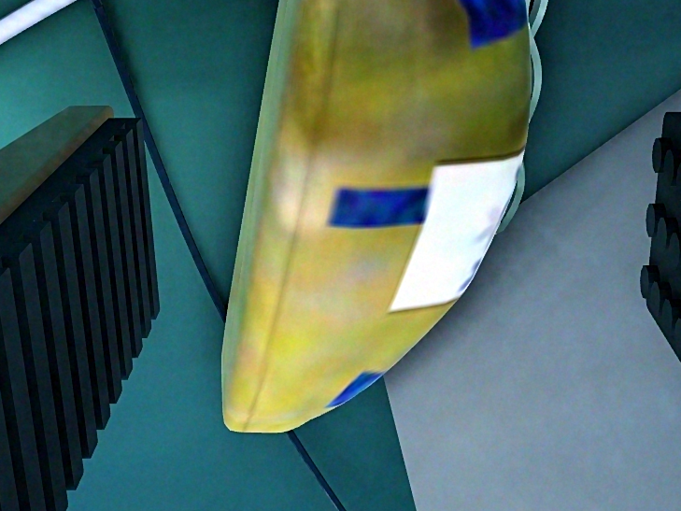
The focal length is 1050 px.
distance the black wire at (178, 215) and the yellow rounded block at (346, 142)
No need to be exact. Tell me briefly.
Just about 0.05 m.

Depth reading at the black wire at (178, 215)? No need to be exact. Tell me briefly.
Depth: 0.17 m.

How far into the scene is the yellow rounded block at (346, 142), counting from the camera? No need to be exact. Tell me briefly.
Maybe 0.13 m.

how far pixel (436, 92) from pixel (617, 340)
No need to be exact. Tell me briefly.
About 0.05 m.

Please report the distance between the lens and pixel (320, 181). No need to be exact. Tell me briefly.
Depth: 0.13 m.

